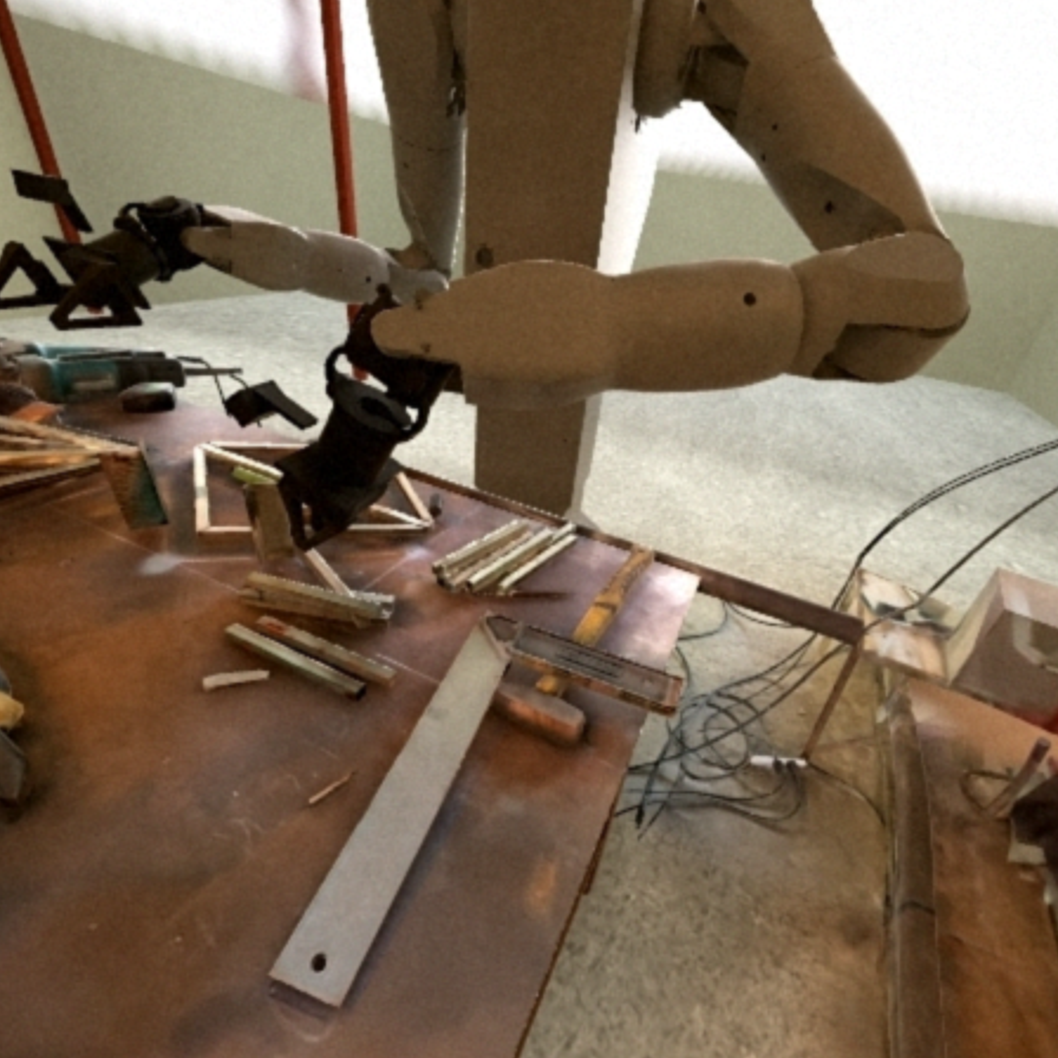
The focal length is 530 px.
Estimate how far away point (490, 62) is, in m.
0.605
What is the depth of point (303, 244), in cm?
80.2
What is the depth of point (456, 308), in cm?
37.7
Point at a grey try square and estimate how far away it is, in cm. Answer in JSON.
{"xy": [478, 671], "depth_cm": 46.9}
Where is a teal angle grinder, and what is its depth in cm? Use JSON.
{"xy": [154, 369], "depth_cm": 94.4}
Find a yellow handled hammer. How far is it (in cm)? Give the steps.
Position in the image: (520, 707)
Edges: (502, 682), (583, 723)
Size in pixels = sqrt((583 - 502)^2 + (723 - 682)^2) = 91 px
Actual size ≈ 8.1 cm
Depth = focal length * actual size / size in pixels = 530 * 8.1 / 91 = 47.2 cm
